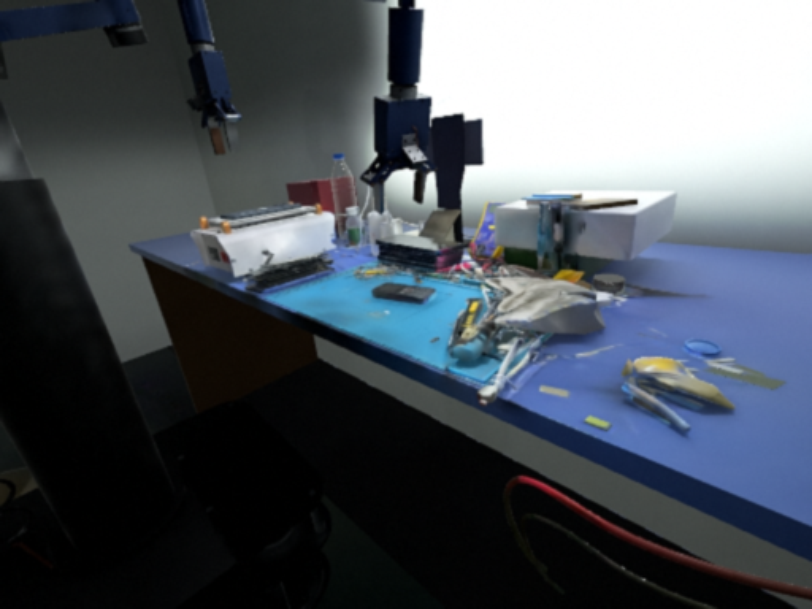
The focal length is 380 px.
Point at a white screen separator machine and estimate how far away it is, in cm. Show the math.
Location: (295, 237)
Edges: (198, 250), (335, 233)
Apparent size = sqrt((335 - 198)^2 + (250 - 233)^2) = 138 px
Actual size ≈ 30.7 cm
Distance from the camera = focal length * actual size / apparent size = 380 * 30.7 / 138 = 84.5 cm
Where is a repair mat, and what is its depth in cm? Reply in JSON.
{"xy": [435, 317], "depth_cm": 51.8}
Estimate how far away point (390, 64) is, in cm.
54.6
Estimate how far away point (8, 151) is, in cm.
48.8
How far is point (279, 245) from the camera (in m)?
0.813
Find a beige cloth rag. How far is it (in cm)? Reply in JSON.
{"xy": [581, 317], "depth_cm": 43.0}
